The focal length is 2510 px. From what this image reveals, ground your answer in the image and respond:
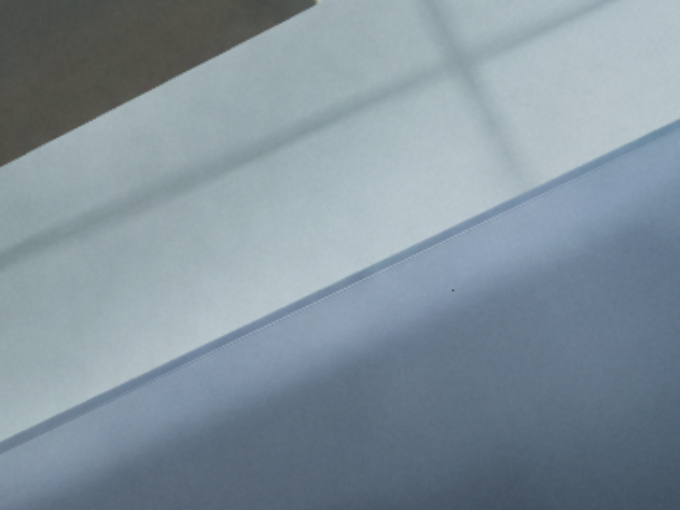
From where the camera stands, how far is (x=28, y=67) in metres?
0.238

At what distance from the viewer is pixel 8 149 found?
0.818ft

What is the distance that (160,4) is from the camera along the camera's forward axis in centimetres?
23.8

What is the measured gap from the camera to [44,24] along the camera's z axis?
23.3 cm

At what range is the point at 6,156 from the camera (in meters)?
0.250

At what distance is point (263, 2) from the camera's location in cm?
24.6

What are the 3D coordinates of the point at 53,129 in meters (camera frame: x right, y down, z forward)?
(-0.028, -0.012, 0.250)

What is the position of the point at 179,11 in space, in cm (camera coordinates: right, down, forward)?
(-1.5, -2.3, 24.1)

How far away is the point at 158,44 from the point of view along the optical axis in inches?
9.61

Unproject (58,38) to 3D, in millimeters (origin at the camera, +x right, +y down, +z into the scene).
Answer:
(-26, -20, 236)

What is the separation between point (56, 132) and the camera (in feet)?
0.822

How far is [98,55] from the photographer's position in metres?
0.241
